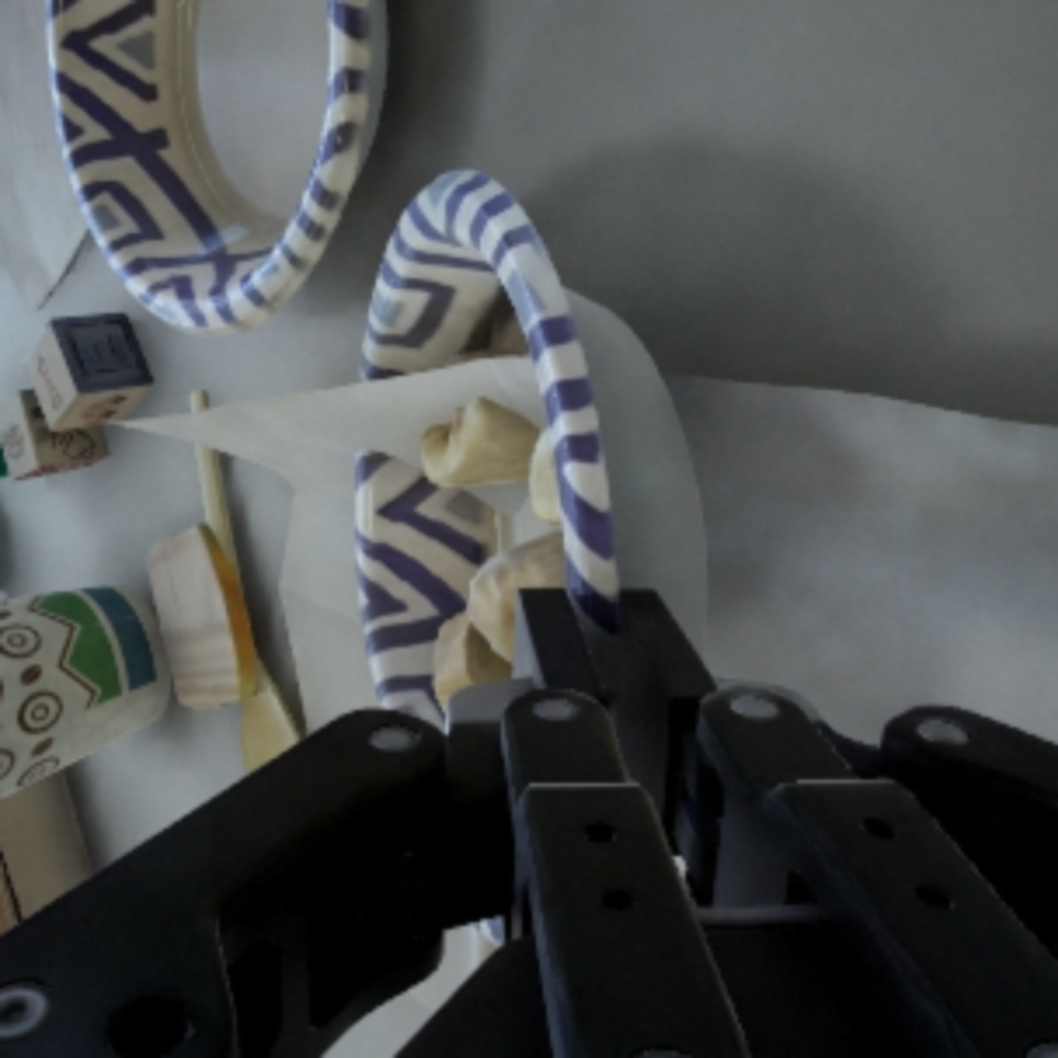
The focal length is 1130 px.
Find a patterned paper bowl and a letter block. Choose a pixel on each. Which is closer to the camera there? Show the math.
Patterned paper bowl: pixel (175, 99), depth: about 35.6 cm
Letter block: pixel (81, 353), depth: about 39.5 cm
Compare the depths: 35.6 < 39.5
Answer: patterned paper bowl
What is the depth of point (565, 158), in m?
0.256
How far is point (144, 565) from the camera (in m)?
0.442
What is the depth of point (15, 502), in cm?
52.3
